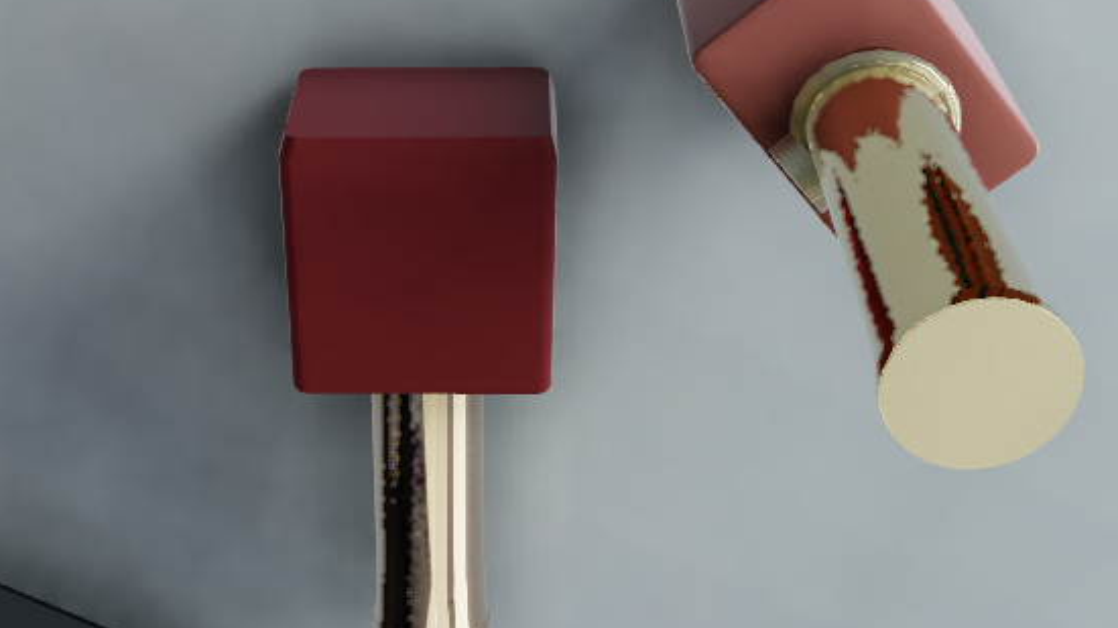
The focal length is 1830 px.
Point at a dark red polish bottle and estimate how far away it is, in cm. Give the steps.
Location: (456, 248)
Endpoints: (418, 67), (418, 394)
Size in pixels = 394 − 67 = 327 px
Actual size ≈ 3.8 cm
Depth = focal length × actual size ÷ size in pixels = 1830 × 3.8 ÷ 327 = 21.3 cm
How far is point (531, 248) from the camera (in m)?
0.204
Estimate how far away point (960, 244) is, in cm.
13.8
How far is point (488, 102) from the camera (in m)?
0.206
